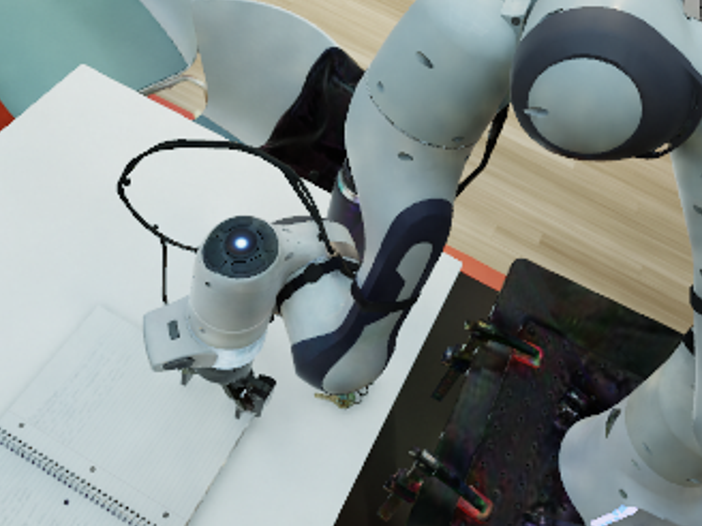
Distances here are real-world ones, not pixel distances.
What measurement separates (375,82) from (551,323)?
0.61 m

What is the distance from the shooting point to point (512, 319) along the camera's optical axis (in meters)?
1.08

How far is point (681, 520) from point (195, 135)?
89.5cm

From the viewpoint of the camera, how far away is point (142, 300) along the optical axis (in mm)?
1118

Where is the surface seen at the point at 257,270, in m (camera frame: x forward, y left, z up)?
(0.712, 0.086, -0.003)

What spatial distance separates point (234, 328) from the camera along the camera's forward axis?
76.7 centimetres

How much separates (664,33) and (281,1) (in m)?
2.33

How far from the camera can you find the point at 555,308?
3.630 ft

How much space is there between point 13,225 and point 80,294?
0.518 ft

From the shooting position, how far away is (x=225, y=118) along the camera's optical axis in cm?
164.5

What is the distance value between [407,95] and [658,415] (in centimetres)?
41.7

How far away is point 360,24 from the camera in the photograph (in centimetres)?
261.3

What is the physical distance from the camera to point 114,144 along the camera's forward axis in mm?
1251

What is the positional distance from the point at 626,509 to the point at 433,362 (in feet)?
3.72

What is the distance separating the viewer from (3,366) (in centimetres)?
103.6

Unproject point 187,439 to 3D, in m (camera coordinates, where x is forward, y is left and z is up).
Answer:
(1.020, 0.209, -0.217)

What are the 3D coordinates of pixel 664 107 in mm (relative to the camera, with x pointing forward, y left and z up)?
(456, -190, 96)

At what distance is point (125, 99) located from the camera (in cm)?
130.4
